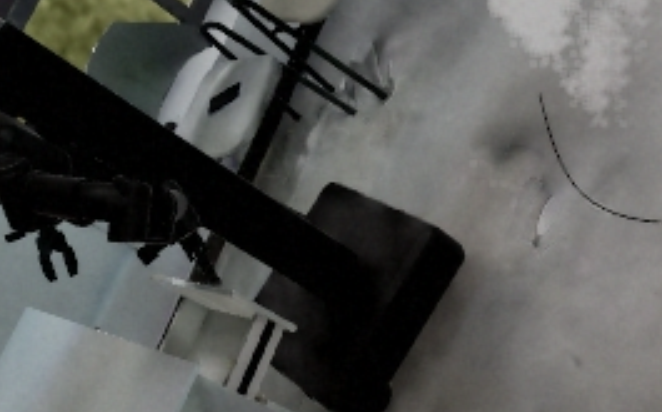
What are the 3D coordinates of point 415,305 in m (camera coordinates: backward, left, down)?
(-2.509, -0.235, 0.278)

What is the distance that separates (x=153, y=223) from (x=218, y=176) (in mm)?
523

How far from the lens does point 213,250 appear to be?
11.861 feet

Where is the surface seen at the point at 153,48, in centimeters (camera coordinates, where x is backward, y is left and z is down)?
(-329.3, 64.8, -57.4)

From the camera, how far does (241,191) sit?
236.4 cm

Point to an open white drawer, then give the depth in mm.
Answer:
(203, 318), 2483 mm

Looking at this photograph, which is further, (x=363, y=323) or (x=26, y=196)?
(x=363, y=323)

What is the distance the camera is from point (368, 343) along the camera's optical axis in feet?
8.072

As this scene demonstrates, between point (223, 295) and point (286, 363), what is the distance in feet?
1.783

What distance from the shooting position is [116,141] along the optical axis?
214.5 centimetres

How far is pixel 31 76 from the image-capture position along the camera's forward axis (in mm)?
2000

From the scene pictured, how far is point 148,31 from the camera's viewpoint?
3266 millimetres

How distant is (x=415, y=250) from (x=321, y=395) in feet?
1.559

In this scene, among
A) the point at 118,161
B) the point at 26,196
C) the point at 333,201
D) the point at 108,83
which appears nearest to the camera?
the point at 26,196

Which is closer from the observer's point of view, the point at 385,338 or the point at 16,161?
the point at 16,161

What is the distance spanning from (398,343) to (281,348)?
0.376m

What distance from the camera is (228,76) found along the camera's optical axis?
332.7cm

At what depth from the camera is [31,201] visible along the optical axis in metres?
1.813
